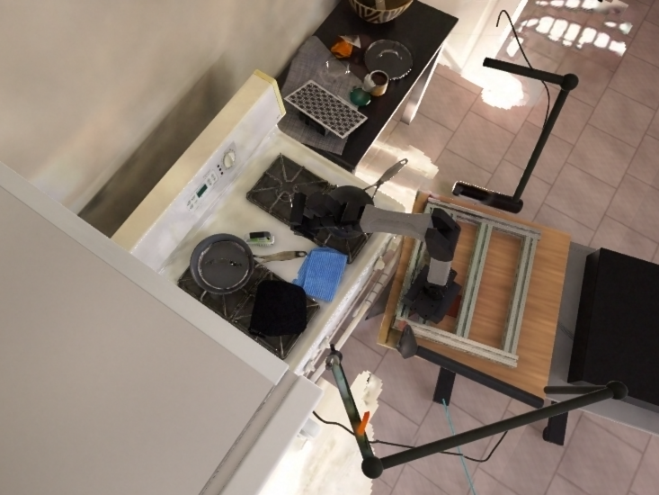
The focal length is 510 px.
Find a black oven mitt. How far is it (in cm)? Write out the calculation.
Position in the image: (284, 299)
Edges: (275, 336), (287, 281)
Size in the image = √((287 - 275)² + (336 - 281)²) = 56 px
Real size ≈ 18.0 cm
Depth = focal length · real size / size in the image = 510 · 18.0 / 56 = 163.9 cm
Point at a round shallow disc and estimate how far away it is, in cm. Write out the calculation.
Position in the image: (382, 59)
Edges: (366, 50), (411, 67)
Size in the image = √((411 - 366)² + (67 - 50)²) = 48 px
Real size ≈ 20.9 cm
Depth = focal length · real size / size in the image = 510 · 20.9 / 48 = 222.1 cm
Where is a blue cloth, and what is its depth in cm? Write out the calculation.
Position in the image: (319, 265)
Edges: (310, 295), (329, 247)
Size in the image = √((329 - 310)² + (295 - 247)²) = 52 px
Real size ≈ 17.9 cm
Depth = focal length · real size / size in the image = 510 · 17.9 / 52 = 175.6 cm
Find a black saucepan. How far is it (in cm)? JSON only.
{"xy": [353, 193], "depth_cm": 171.9}
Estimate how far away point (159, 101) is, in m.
1.55
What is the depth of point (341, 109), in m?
2.10
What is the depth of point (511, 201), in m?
1.89
